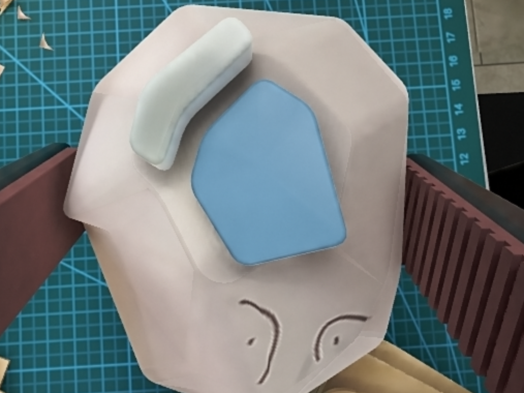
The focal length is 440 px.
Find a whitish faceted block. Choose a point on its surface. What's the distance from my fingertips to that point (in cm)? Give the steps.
Where the fingertips would meet: at (236, 180), depth: about 11.1 cm
Whitish faceted block: at (298, 212), depth: about 6.7 cm
Ahead = object depth - fingertip depth = 6.7 - 11.1 = -4.4 cm
Right of the fingertips: about 0.9 cm
Down from the fingertips: about 0.8 cm
Straight-line distance = sqrt(ahead^2 + right^2 + down^2) = sqrt((-4.4)^2 + 0.9^2 + 0.8^2) = 4.6 cm
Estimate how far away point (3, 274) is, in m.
0.068
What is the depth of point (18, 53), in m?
0.178
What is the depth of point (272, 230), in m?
0.067
